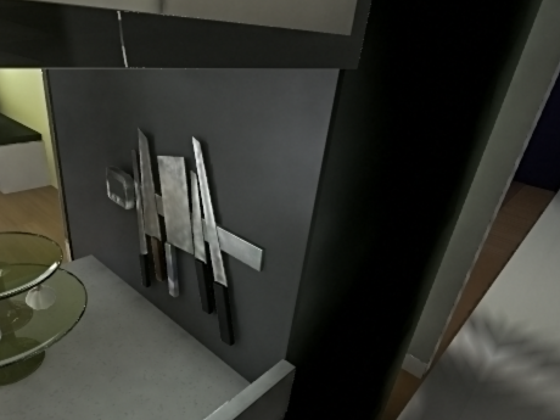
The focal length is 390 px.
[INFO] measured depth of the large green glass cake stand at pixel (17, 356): 49.8 cm
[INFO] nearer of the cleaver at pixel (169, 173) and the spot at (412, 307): The cleaver at pixel (169, 173)
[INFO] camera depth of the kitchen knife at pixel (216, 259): 62.5 cm
